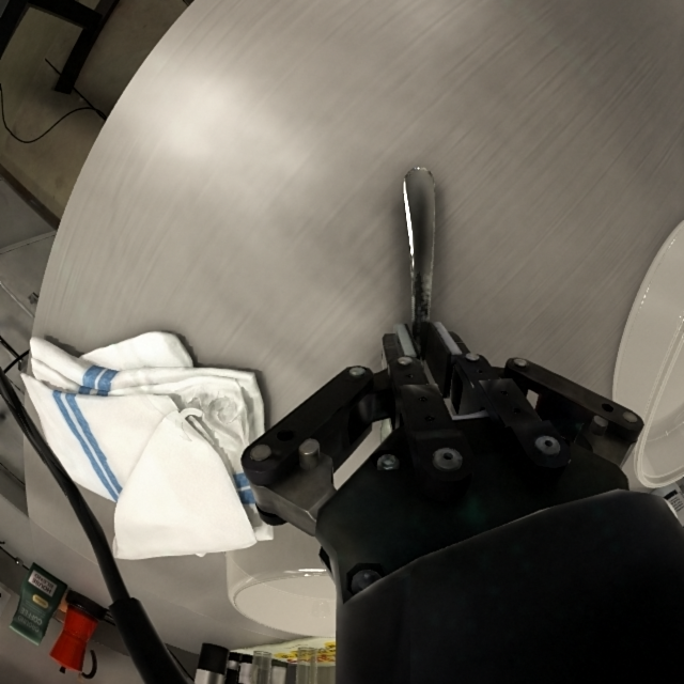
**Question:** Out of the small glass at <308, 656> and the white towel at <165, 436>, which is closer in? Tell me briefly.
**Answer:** The white towel, it seems.

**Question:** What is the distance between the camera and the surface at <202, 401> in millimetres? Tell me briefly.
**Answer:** That's 177 millimetres.

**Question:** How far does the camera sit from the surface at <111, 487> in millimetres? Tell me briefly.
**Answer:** It's 218 millimetres away.

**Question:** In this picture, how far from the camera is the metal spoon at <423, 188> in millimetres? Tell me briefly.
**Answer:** It's 134 millimetres away.

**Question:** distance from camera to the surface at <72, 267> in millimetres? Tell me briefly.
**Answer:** About 162 millimetres from the camera.

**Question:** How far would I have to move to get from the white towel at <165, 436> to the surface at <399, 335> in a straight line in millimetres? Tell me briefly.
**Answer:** Somewhere around 153 millimetres.

